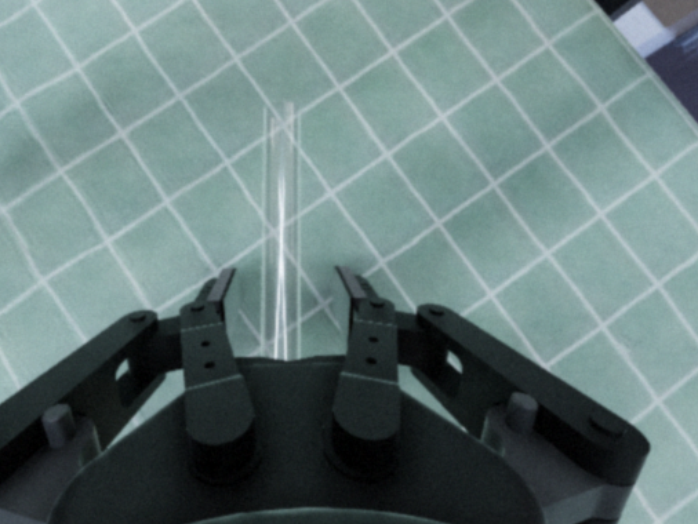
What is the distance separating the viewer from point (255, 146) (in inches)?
6.58

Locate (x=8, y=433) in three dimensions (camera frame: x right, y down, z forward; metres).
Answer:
(-0.068, 0.034, 0.051)

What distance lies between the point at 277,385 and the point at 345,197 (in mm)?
123

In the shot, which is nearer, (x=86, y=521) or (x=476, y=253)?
(x=86, y=521)

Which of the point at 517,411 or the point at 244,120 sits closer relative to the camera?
the point at 517,411

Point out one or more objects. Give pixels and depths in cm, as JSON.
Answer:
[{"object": "clear tube", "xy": [277, 148], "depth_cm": 14.9}]

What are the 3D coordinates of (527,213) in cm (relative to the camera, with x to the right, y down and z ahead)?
(9.2, -2.9, 20.2)

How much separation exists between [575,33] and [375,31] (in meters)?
0.117

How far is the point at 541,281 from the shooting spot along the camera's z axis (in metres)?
0.200

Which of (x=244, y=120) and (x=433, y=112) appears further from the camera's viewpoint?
(x=433, y=112)

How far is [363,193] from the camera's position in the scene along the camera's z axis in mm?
181

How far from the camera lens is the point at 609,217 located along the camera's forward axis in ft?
0.694

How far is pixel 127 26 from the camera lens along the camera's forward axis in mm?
151

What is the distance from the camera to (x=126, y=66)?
0.151 meters

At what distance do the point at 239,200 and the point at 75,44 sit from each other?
13.3 cm

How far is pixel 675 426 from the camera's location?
0.703 ft

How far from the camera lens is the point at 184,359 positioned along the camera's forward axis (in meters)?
0.070

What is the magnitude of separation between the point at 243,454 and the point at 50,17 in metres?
0.249
